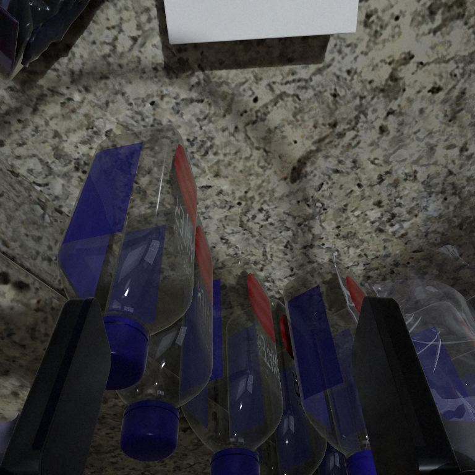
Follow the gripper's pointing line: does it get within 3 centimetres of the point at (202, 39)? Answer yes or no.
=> Yes.
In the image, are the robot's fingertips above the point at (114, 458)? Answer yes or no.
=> Yes.
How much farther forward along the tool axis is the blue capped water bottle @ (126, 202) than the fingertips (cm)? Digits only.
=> 13.9
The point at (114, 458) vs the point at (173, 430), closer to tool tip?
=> point at (173, 430)
